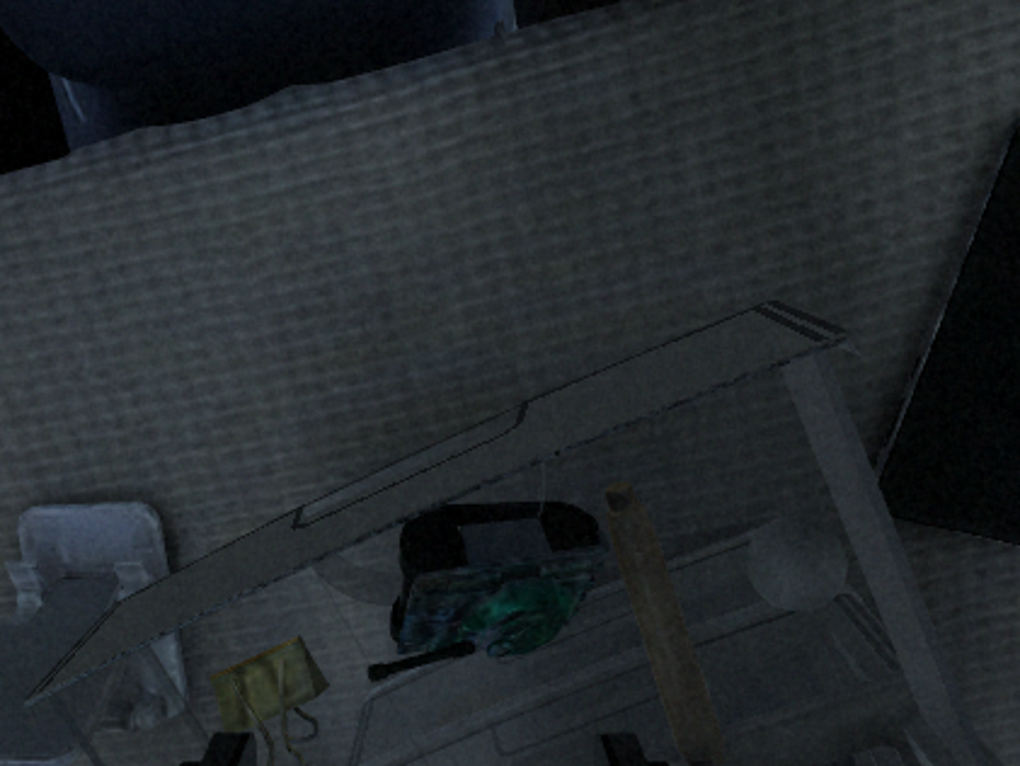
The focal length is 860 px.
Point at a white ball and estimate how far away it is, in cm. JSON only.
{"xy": [800, 580], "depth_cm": 21.7}
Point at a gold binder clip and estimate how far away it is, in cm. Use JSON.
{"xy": [267, 684], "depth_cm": 25.6}
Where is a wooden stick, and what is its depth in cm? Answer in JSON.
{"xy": [696, 704], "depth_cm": 24.0}
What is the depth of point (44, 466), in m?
0.394
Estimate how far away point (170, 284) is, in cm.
36.7
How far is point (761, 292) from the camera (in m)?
0.351
